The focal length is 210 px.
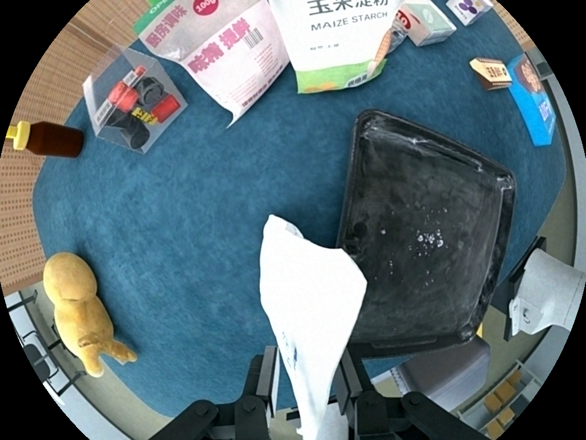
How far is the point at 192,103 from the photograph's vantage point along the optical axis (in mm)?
203

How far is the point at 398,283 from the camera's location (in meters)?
0.23

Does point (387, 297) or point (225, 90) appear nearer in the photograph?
point (225, 90)

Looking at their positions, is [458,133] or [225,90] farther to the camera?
[458,133]

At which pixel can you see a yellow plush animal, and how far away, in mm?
(84, 313), 185 mm

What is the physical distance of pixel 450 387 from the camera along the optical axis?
232 millimetres

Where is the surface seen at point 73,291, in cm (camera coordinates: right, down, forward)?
(-33.7, 11.0, 17.2)

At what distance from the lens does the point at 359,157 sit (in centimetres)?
20.5

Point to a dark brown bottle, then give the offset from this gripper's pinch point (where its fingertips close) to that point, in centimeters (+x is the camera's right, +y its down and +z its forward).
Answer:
(72, 151), offset (-37.3, -19.3, 9.0)

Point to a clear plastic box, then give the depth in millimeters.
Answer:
[118, 96], 131 millimeters

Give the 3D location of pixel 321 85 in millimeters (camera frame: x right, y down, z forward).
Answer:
(29, -134, 173)

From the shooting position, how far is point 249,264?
0.23 meters

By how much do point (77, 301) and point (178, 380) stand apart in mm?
227

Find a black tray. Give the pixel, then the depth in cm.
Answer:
(411, 202), 21.2 cm

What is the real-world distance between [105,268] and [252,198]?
285 millimetres

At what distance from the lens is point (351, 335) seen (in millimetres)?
232

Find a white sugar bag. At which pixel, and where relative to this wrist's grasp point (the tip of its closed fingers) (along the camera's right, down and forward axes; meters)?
[311, 298], offset (-0.001, -0.055, -0.034)

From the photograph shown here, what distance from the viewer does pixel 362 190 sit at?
0.21 metres

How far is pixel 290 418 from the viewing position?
251mm

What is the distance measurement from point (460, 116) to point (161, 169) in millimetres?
412

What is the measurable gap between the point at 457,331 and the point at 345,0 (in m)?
0.45
